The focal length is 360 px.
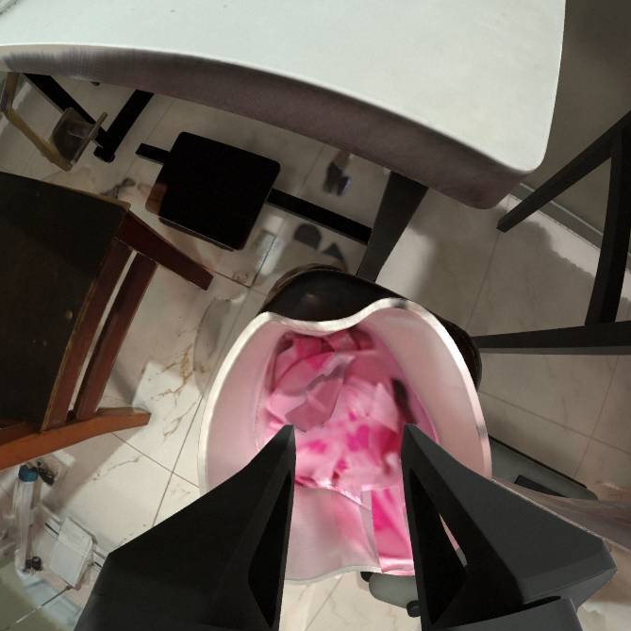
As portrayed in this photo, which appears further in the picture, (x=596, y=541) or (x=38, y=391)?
(x=38, y=391)

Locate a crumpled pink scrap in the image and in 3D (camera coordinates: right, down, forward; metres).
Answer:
(317, 389), at (0.001, 0.065, 0.309)

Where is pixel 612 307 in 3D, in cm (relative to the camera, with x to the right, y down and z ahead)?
(36.7, -0.5, 33.5)

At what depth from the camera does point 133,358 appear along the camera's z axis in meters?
0.91

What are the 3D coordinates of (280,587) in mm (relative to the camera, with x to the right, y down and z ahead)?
(-10, 76, 79)

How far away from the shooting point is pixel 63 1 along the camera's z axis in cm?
11.8

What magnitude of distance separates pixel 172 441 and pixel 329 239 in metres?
0.70

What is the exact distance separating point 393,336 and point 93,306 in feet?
1.58

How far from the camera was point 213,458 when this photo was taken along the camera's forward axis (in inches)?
7.55

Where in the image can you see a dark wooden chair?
(68, 249)

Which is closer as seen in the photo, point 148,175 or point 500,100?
point 500,100

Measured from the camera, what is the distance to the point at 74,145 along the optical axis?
0.37m

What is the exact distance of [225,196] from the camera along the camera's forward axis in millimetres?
839

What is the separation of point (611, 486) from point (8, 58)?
5.134 feet

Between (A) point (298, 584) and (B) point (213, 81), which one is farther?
(A) point (298, 584)

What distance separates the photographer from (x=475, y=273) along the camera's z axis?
0.89m

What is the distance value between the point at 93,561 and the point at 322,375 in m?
1.12

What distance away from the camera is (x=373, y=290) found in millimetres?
414

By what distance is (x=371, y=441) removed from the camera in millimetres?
287
